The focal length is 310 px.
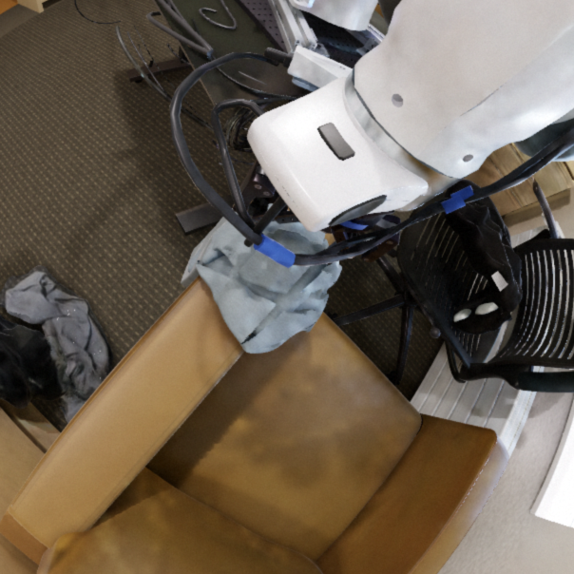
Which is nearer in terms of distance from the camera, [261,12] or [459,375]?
[261,12]

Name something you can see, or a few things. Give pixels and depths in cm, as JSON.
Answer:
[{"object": "black cloth", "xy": [484, 221], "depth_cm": 69.2}, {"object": "black bag", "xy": [9, 346], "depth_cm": 62.0}, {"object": "chair", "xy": [514, 367], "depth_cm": 61.4}]

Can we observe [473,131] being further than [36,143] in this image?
No

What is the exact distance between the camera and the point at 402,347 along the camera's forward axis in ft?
3.706

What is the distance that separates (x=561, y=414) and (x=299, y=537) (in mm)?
817

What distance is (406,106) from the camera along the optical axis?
11.4 cm

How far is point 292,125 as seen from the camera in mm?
136

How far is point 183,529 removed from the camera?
368 millimetres

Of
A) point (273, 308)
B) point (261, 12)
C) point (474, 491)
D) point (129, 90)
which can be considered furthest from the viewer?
point (129, 90)

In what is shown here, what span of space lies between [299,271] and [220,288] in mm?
93

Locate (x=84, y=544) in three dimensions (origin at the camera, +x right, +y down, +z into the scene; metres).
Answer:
(-0.259, 0.327, 0.234)

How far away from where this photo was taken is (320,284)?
1.255 feet

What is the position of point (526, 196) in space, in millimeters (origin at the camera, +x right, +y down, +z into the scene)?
(1299, -521, 1281)

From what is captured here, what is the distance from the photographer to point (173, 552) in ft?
1.005

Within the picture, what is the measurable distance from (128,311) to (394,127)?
102.0 cm

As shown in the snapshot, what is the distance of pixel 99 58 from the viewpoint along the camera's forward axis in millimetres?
1077

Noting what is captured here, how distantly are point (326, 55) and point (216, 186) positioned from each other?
0.769 metres

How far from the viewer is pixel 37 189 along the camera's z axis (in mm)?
896
